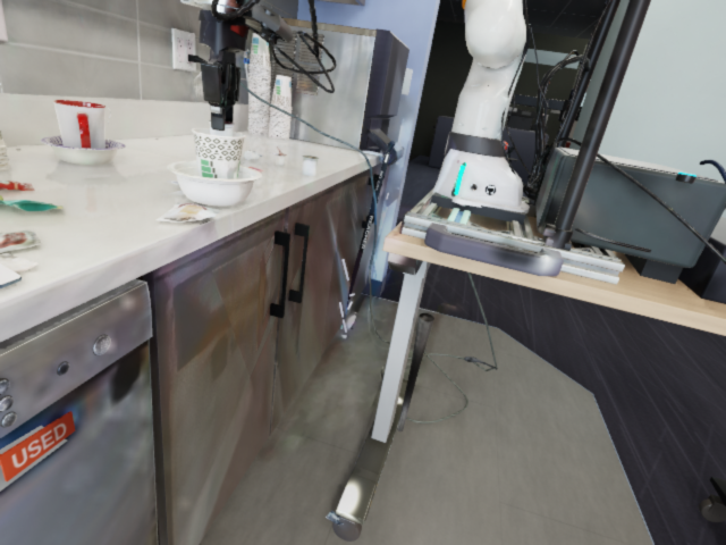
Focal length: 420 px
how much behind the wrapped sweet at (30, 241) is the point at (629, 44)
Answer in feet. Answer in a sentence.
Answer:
My estimate is 0.5ft.
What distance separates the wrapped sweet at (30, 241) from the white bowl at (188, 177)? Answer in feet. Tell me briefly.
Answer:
Roughly 0.8ft.
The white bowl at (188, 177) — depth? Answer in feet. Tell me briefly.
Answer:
2.3ft.
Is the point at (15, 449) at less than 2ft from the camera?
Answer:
Yes.
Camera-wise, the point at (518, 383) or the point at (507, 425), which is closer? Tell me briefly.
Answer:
Closer: the point at (507, 425)
